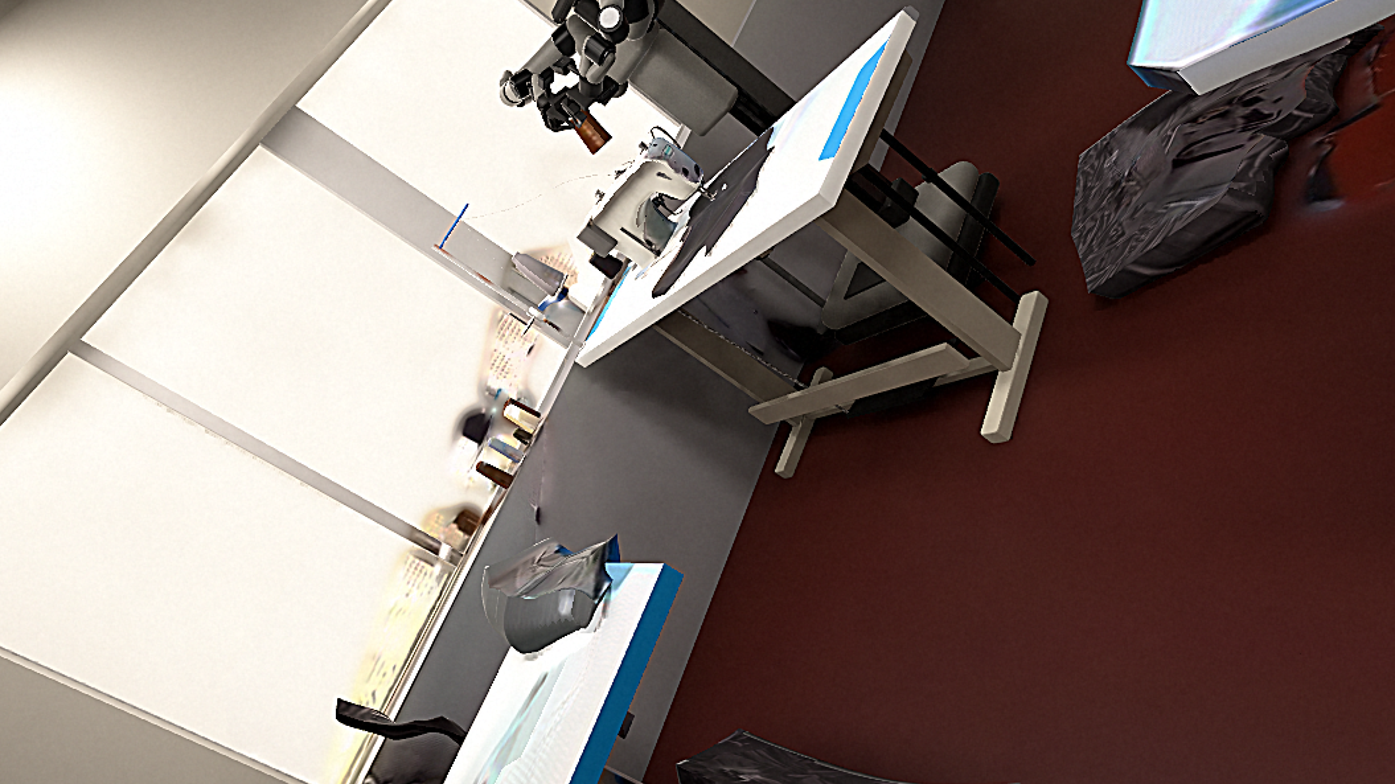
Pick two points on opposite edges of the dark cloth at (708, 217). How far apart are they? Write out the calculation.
Real size: about 48.5 cm
Edges: (651, 293), (773, 131)
Size in the image = sqrt((773 - 651)^2 + (293 - 131)^2) = 203 px
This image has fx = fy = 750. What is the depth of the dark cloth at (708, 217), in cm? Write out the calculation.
Distance = focal length * real size / size in the image = 750 * 48.5 / 203 = 179.2 cm
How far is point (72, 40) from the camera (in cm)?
201.4
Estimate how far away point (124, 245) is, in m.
1.945
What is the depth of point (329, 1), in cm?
237.5
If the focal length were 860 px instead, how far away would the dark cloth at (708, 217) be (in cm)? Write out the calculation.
Distance = focal length * real size / size in the image = 860 * 48.5 / 203 = 205.5 cm
